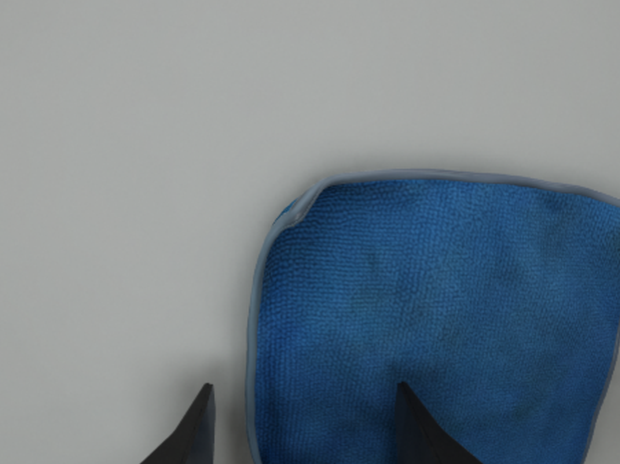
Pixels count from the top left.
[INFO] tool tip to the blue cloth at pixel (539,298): 4 inches
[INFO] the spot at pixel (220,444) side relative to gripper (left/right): left
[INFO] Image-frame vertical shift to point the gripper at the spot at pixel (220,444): down
